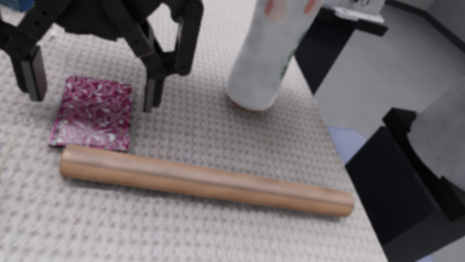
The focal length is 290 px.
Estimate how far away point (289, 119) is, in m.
0.360
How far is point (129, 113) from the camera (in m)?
0.272
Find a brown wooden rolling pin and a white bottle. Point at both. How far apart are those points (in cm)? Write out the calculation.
Brown wooden rolling pin: pixel (259, 189), depth ~ 23.9 cm
White bottle: pixel (256, 83), depth ~ 30.6 cm
Gap across the image ~ 10.2 cm
Depth gap = 30.6 - 23.9 = 6.7 cm
Straight-line distance = sqrt(gap across the image**2 + depth gap**2) = sqrt(10.2**2 + 6.7**2) = 12.2 cm
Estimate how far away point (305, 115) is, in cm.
37.6
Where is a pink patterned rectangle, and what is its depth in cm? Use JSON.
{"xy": [91, 102], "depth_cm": 26.6}
